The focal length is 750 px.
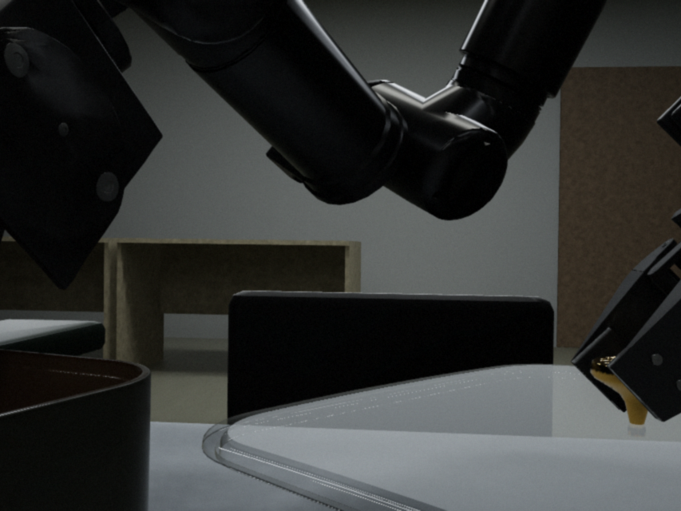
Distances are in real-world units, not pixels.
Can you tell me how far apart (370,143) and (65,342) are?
1.158 feet

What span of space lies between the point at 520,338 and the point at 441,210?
520 mm

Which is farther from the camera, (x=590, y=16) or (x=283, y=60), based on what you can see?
(x=590, y=16)

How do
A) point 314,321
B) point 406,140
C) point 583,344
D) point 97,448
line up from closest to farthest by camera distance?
point 97,448 < point 583,344 < point 406,140 < point 314,321

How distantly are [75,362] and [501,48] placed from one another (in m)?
0.387

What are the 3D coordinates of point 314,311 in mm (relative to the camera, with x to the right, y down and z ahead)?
(-37, 79, 1058)

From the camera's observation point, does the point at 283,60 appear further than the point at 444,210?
No

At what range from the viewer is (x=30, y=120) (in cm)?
27.7

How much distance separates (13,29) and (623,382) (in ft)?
0.819

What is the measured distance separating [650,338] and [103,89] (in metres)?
0.236

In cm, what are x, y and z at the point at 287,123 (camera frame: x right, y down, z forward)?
(-3.2, -8.0, 45.5)

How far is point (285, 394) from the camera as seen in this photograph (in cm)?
106.4

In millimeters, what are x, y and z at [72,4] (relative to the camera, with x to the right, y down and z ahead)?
(-106, -99, 301)

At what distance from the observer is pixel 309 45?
17.03 inches

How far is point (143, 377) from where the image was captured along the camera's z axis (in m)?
0.265

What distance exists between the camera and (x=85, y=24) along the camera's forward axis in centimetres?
30.9

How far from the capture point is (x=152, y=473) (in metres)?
0.417

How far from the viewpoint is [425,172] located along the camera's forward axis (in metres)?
0.533

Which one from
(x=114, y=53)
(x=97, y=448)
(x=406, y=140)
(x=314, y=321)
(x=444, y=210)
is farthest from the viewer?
(x=314, y=321)

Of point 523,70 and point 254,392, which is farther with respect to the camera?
point 254,392

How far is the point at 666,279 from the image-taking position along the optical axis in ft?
0.960

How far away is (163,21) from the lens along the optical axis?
362 mm

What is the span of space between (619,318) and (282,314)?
0.789 m
